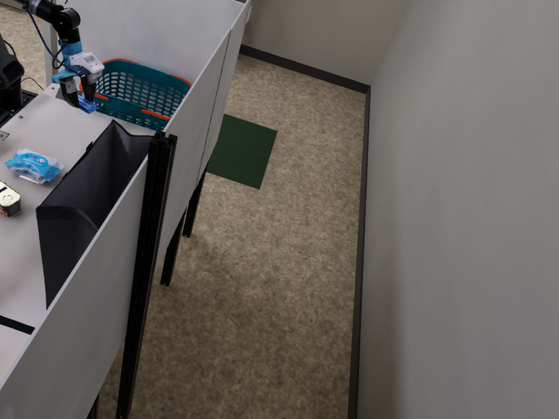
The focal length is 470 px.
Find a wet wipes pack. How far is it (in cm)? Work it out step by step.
Position in the image: (32, 164)
Edge pixels: (28, 177), (38, 153)
Apparent size = sqrt((38 - 28)^2 + (177 - 153)^2) = 26 px
Actual size ≈ 7.4 cm
Distance = focal length * actual size / apparent size = 470 * 7.4 / 26 = 133.8 cm
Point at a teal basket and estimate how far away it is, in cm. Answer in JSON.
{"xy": [110, 99], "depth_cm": 162.7}
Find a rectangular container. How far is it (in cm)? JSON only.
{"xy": [3, 196], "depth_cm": 122.7}
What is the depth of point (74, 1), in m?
1.754
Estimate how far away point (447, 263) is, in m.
1.465
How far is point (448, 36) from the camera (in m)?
2.199
